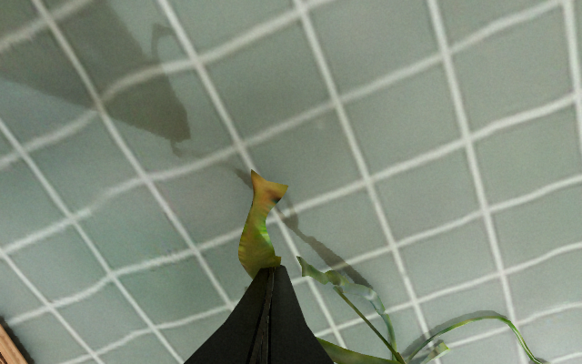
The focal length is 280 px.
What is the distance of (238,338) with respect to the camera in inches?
2.21

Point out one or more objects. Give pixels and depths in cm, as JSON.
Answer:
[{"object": "green strip", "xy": [345, 356], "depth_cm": 9.9}]

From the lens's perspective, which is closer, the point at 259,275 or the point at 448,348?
the point at 259,275

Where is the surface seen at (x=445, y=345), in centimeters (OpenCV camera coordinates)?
(9.1, 9.6, 16.7)

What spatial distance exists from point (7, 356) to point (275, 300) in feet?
0.639

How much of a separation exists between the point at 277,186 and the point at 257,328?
3.9 centimetres

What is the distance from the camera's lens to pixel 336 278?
140 mm

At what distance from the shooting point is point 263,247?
0.301 ft

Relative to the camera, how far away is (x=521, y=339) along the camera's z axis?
0.165 metres

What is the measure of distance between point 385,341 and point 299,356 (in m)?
0.080

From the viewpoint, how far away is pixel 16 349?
0.167 m

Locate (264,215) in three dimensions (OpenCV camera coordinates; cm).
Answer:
(-0.8, 1.0, 8.6)

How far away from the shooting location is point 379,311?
15.9 cm

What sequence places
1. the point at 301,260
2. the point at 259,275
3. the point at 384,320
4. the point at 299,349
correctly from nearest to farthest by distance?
1. the point at 299,349
2. the point at 259,275
3. the point at 301,260
4. the point at 384,320

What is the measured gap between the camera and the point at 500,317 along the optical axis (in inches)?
6.32

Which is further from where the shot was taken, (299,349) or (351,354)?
(351,354)

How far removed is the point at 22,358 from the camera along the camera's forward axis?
168 mm
